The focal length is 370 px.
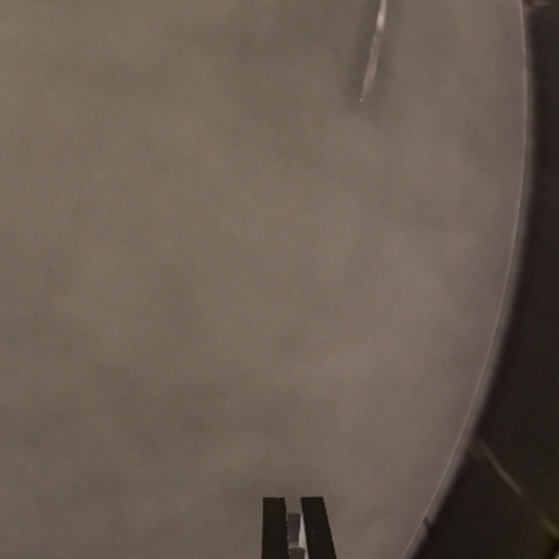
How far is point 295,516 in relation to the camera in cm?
9.0

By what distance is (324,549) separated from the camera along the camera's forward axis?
0.07 m

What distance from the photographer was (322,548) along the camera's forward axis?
7.4 centimetres

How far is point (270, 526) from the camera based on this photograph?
3.23 inches

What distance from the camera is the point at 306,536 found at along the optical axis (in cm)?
7.8

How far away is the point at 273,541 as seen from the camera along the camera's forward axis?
77 mm

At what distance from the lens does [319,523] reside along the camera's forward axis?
0.273 ft

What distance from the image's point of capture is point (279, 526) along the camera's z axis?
0.268ft
